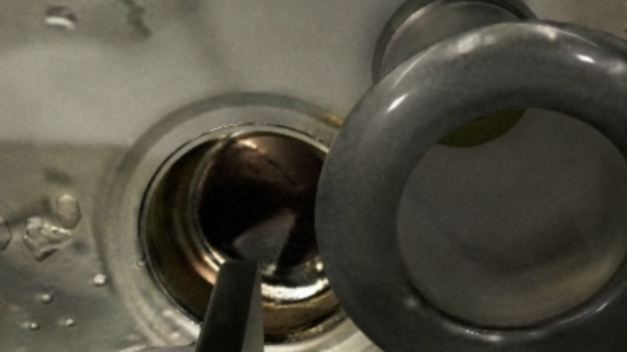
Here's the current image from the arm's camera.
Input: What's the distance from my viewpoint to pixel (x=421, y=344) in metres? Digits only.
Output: 0.191
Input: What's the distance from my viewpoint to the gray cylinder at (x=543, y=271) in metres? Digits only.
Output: 0.209
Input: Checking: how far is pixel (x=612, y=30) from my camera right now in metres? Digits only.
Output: 0.292
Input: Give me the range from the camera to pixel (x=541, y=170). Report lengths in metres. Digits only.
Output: 0.252
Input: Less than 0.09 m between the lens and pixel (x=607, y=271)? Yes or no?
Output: no
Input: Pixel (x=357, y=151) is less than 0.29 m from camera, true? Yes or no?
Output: yes
